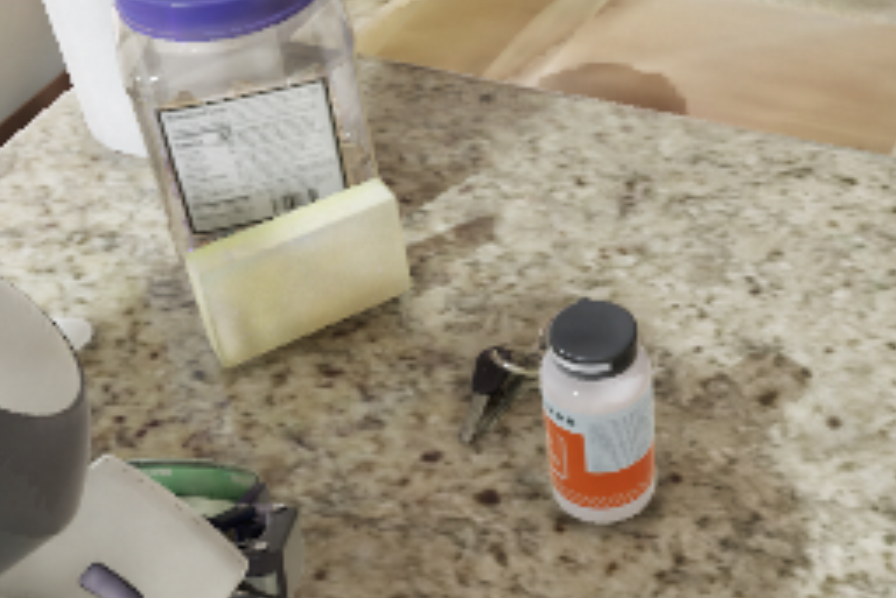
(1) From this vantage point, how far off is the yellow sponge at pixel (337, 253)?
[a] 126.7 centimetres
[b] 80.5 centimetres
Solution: [b]
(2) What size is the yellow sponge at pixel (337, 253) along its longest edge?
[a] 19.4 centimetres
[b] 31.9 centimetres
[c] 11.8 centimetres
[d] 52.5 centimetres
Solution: [c]
